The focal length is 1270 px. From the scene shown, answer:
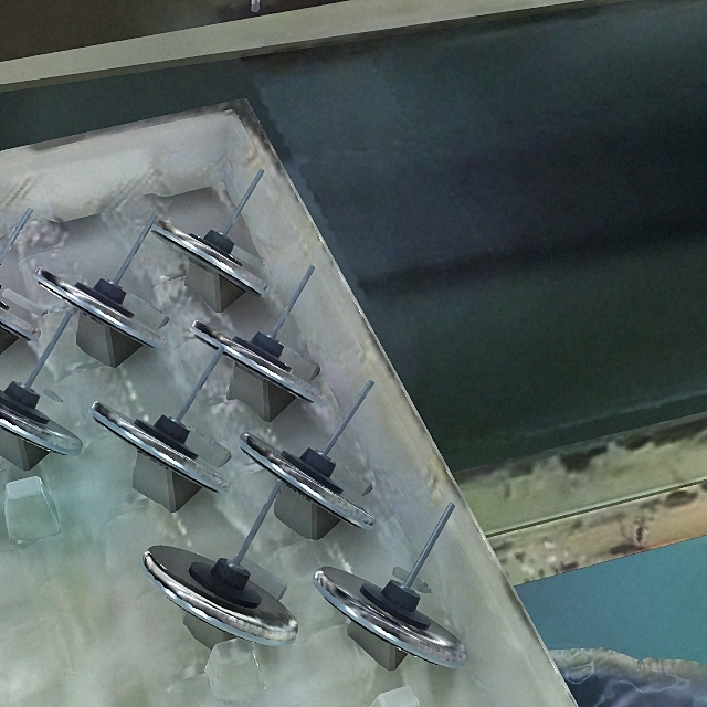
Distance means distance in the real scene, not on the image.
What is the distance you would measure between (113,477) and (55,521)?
19 millimetres

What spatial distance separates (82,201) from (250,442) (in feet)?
0.398

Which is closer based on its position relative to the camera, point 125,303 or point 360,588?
point 360,588

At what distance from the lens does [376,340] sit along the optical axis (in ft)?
1.078

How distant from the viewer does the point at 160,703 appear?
0.286 m

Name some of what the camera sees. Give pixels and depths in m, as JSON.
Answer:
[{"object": "flywheel", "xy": [103, 304], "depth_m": 0.324}]

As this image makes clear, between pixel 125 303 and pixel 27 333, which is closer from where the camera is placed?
pixel 27 333

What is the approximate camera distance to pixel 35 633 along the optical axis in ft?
0.960

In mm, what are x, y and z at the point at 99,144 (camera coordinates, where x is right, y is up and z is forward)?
(-74, 61, 372)

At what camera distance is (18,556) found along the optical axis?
0.305 meters

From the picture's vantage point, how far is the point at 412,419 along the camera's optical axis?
31.2 cm

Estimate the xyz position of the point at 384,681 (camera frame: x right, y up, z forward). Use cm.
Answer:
(0.7, -7.5, 29.2)

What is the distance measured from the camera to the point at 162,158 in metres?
0.385

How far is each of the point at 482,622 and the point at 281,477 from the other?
0.056m

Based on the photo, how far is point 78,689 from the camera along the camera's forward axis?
28.7cm

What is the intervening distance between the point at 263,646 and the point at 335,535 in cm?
3.5

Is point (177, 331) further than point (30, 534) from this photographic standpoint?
Yes

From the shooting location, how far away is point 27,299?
14.26 inches
